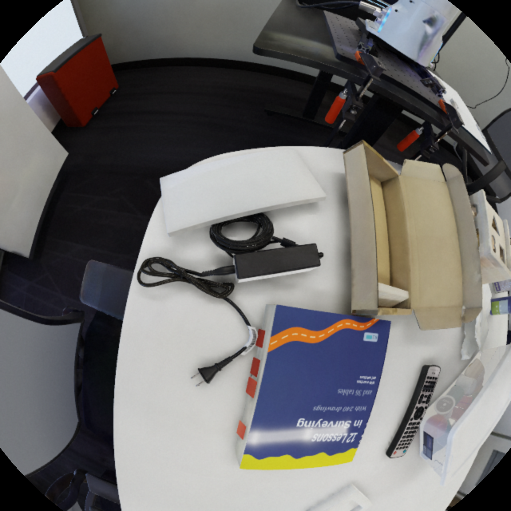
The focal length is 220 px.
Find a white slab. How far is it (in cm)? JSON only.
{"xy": [239, 186], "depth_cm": 30.3}
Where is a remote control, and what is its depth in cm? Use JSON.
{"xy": [415, 410], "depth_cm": 26.2}
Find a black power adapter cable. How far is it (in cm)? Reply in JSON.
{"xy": [221, 244], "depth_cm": 27.5}
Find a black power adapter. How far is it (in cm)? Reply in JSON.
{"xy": [305, 254], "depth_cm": 27.1}
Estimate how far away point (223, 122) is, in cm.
125.5
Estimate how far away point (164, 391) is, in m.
0.252
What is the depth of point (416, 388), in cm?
28.5
